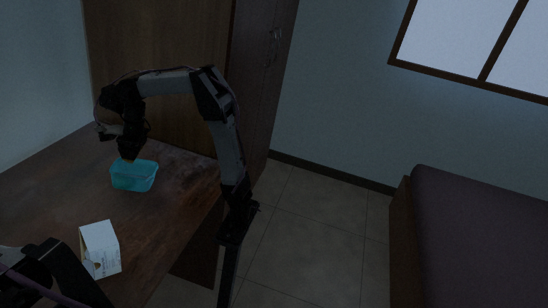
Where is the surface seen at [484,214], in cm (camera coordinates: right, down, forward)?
(114.0, 33.0, 184.9)

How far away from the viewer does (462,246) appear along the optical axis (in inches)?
63.08

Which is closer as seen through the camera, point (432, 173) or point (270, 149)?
point (432, 173)

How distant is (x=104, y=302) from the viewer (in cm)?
35.3

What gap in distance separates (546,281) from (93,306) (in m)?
1.86

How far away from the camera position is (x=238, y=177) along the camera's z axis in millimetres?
948

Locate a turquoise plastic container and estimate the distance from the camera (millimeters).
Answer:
(140, 180), 1058 millimeters

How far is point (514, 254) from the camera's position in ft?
5.31

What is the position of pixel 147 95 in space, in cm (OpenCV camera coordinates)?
(-33.7, -15.7, 91.1)

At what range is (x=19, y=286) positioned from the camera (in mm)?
318

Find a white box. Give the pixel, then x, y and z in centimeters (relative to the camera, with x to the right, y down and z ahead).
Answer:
(106,243), at (-38.3, 20.5, 78.3)

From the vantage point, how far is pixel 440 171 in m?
2.16

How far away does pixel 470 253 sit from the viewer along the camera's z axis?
157.2 centimetres

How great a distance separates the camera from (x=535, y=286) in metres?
1.47

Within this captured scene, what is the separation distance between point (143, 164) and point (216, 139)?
361mm

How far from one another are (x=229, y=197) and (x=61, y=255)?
2.088ft

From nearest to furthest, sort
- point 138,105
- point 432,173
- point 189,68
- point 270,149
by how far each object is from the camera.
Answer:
point 189,68 → point 138,105 → point 432,173 → point 270,149

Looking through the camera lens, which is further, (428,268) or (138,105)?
(428,268)

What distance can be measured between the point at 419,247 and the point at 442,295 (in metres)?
0.34
